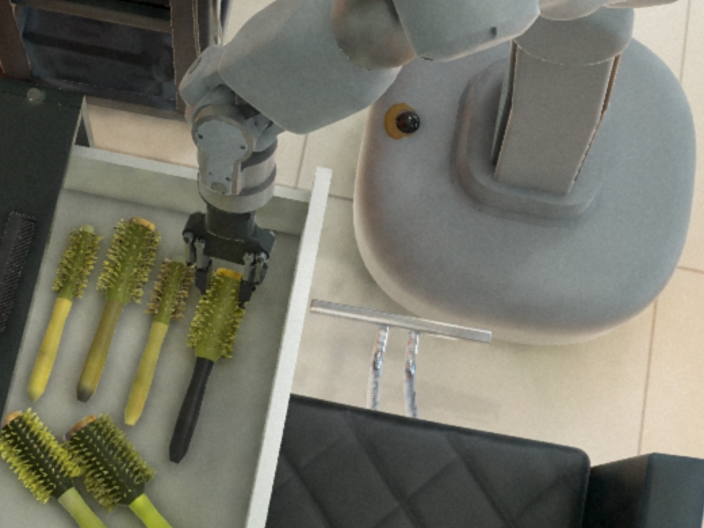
The straight-line distance between the small green round brush located at (85, 233) and the large green round brush located at (123, 484) is 0.28 meters.
Given the spot at (626, 90) and the spot at (95, 435), the farther one from the lens is the spot at (626, 90).
As the crow flies, the spot at (456, 513) to the spot at (626, 90) is 0.87 meters.
